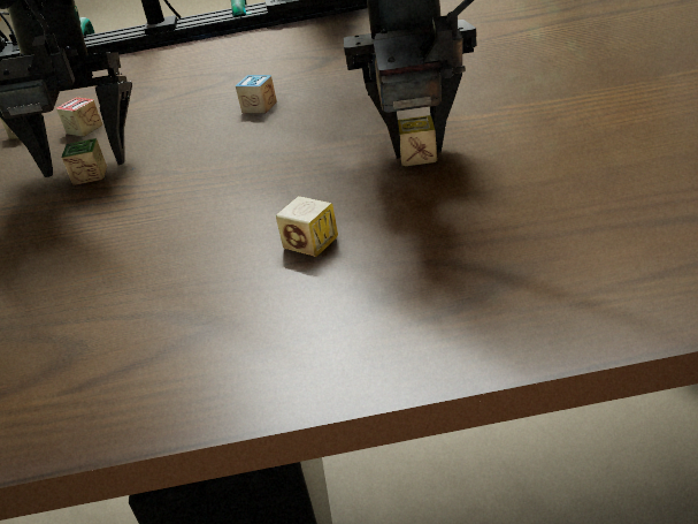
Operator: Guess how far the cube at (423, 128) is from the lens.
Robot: 606 millimeters
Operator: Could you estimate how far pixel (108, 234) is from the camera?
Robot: 597 millimeters
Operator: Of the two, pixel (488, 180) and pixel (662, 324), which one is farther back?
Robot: Pixel (488, 180)
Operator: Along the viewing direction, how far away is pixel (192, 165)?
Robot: 680 millimeters
